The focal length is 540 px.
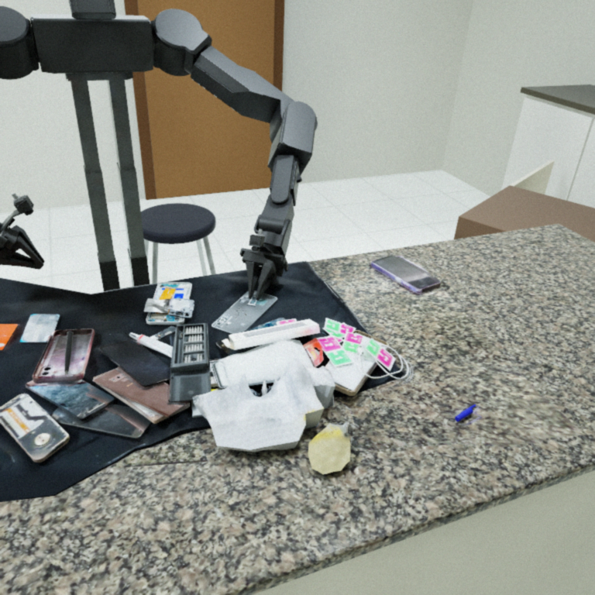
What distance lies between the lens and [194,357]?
98.1cm

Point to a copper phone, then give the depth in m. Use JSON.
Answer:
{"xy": [156, 397], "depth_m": 0.895}

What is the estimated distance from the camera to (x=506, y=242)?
153.7 cm

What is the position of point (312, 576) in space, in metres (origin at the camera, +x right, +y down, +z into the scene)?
(0.020, 0.374, 0.726)

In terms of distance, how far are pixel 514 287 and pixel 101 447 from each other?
3.272ft

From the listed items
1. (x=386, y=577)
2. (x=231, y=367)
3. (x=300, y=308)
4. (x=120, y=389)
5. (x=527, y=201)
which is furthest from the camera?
(x=527, y=201)

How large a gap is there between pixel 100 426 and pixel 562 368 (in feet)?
2.794

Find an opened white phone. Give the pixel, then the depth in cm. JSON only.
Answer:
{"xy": [181, 290], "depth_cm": 122.0}

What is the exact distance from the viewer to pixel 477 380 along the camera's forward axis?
1011 mm

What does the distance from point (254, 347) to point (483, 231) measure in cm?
123.0

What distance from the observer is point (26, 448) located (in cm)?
79.8

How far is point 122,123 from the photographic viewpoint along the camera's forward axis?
150.2cm

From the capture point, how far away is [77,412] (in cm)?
86.4

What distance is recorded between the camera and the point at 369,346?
39.79 inches

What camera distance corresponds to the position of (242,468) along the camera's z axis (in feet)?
2.668

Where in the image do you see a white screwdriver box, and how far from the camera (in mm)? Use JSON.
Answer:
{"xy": [242, 337], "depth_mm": 1012}

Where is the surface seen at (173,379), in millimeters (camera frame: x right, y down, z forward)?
(-217, 143, 945)

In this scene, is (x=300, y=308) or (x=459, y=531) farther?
(x=300, y=308)

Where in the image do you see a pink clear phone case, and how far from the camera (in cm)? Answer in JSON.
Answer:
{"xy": [56, 355], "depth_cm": 99.4}

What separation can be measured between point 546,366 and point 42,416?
91.0 cm

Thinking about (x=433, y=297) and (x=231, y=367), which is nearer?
(x=231, y=367)
